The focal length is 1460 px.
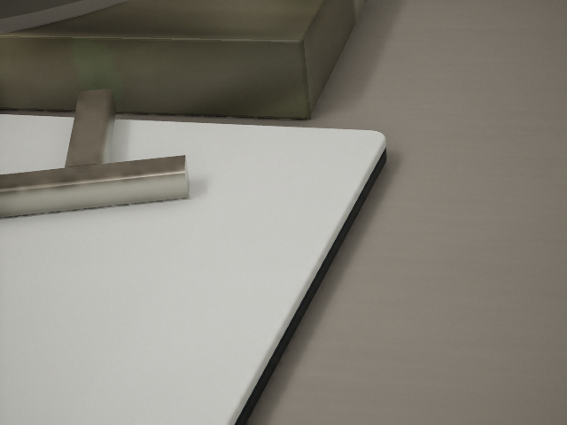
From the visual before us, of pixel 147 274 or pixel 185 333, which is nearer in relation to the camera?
pixel 185 333

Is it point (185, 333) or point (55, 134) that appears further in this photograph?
point (55, 134)

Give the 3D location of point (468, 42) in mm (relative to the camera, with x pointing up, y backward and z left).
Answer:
(65, -557, -70)

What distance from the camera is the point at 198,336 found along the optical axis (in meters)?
0.376

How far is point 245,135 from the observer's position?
48.0 cm

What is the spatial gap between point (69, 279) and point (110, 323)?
29mm

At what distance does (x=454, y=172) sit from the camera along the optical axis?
0.464 metres

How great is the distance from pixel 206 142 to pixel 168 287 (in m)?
0.091

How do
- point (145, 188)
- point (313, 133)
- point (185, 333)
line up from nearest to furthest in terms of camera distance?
1. point (185, 333)
2. point (145, 188)
3. point (313, 133)

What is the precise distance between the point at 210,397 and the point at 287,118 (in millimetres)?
177

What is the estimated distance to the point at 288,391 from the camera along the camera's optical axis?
0.368 m

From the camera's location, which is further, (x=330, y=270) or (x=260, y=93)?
(x=260, y=93)

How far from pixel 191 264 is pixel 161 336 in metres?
0.036

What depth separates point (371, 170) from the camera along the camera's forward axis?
455 millimetres

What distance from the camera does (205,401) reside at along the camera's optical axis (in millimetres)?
350

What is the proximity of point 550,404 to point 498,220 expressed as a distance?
9.2cm

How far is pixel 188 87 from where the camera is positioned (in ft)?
1.690

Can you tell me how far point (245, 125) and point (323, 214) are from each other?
7.1cm

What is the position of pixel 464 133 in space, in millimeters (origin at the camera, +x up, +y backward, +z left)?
(26, -488, -60)

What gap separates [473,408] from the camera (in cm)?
35.4

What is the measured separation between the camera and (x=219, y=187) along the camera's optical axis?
44.9 centimetres

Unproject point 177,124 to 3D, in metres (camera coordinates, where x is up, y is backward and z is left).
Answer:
(0.030, -0.493, 0.036)

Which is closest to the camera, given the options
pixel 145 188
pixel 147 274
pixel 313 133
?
pixel 147 274
